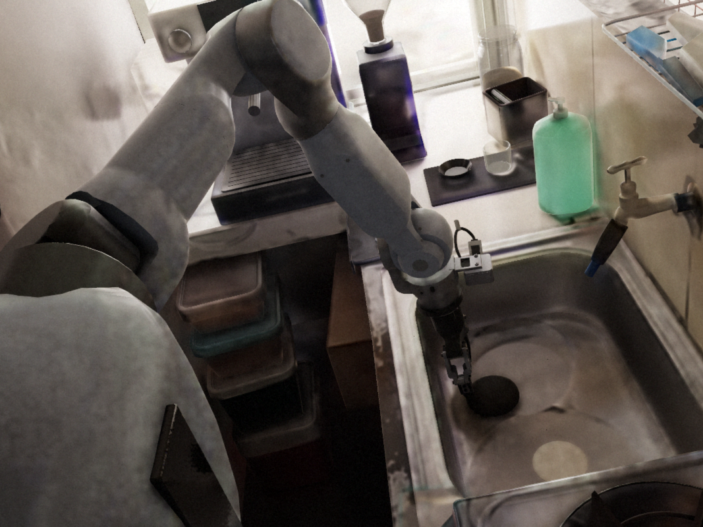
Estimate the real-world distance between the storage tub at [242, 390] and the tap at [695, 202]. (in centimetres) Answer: 109.2 cm.
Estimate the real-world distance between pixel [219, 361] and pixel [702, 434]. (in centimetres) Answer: 104.0 cm.
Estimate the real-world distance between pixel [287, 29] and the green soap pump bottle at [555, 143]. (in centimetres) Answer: 63.5 cm.
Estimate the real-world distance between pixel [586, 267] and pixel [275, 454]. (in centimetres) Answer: 94.0 cm.
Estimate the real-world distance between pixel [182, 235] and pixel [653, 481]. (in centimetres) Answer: 52.2 cm.
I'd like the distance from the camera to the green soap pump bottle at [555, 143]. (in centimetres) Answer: 122.6 cm.
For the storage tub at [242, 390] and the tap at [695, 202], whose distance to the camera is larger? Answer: The storage tub.
